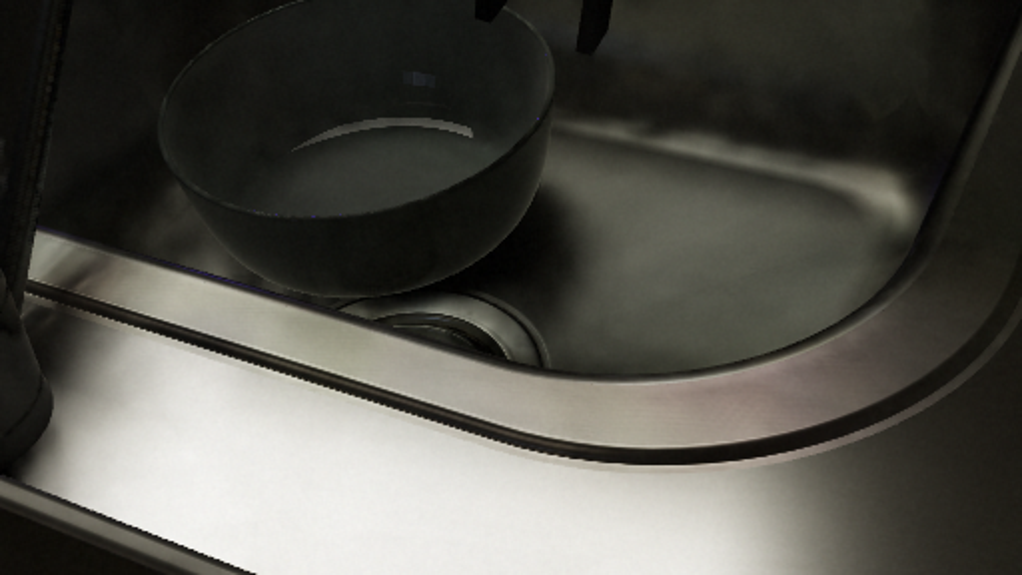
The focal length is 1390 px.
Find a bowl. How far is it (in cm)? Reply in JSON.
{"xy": [316, 128], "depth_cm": 69.8}
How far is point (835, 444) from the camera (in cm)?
32.7
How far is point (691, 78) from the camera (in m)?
0.687
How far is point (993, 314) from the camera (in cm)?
35.3
